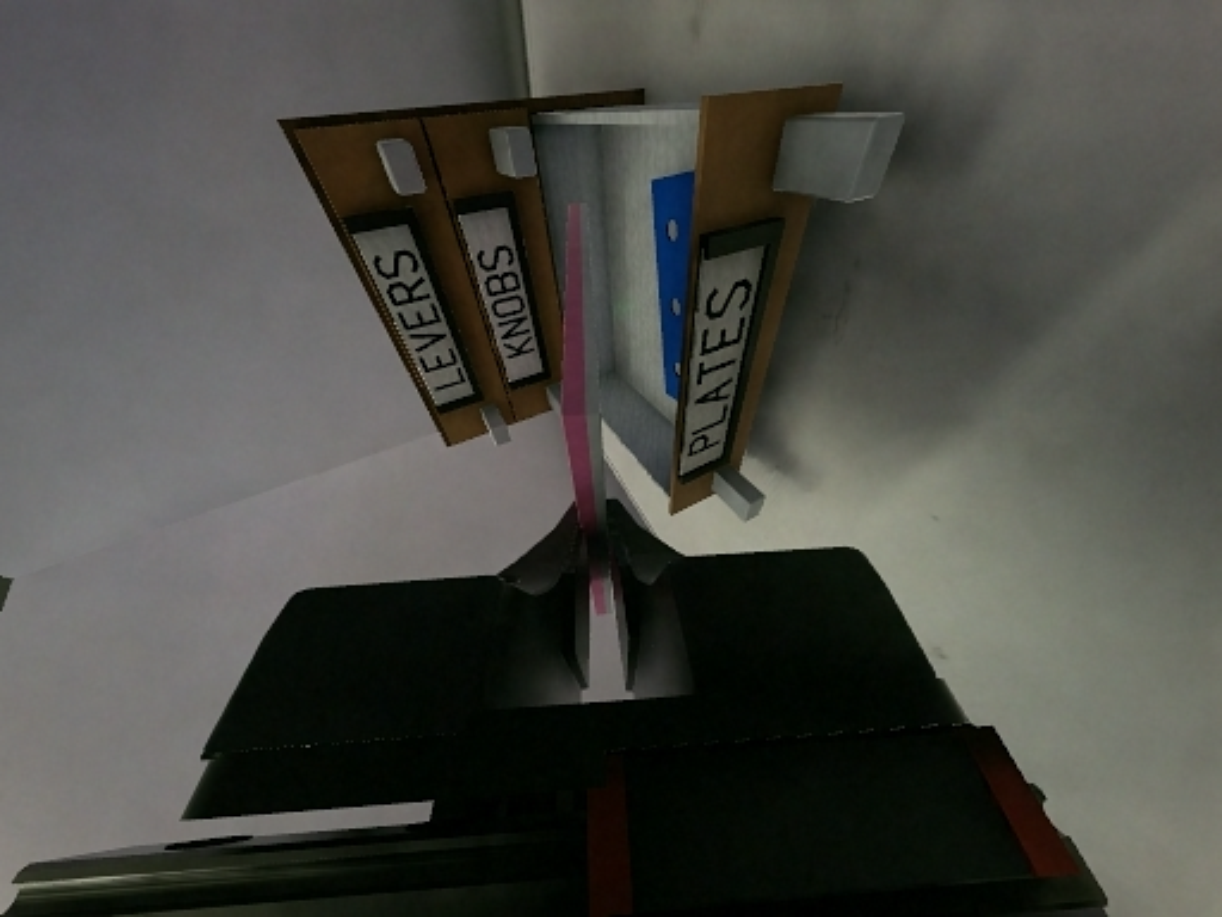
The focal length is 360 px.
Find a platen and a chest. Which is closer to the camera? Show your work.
Platen: pixel (578, 421), depth ~ 7.4 cm
Chest: pixel (793, 161), depth ~ 12.4 cm
Depths: 7.4 < 12.4
Closer: platen
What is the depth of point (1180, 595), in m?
0.12
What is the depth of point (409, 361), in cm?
26.6
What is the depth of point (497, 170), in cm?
22.0
